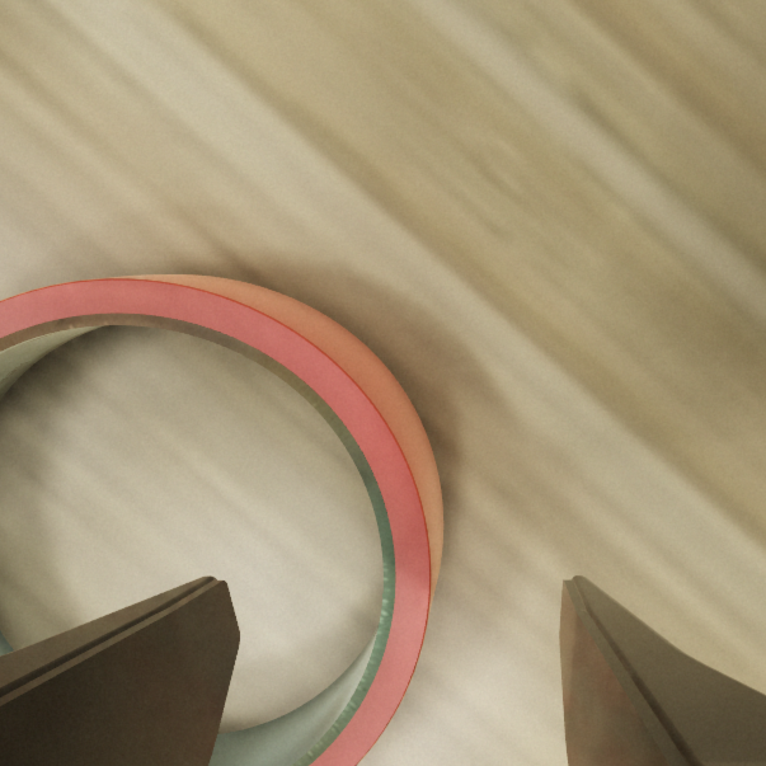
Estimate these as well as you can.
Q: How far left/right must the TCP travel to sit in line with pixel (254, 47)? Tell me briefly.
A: Roughly 1.1 in to the left for pixel (254, 47).
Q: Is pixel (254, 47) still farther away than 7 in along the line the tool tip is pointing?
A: no
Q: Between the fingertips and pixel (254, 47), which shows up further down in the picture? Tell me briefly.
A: The fingertips are further down in the picture.
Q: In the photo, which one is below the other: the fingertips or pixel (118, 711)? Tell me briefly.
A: Pixel (118, 711) appears below the fingertips in the photo.
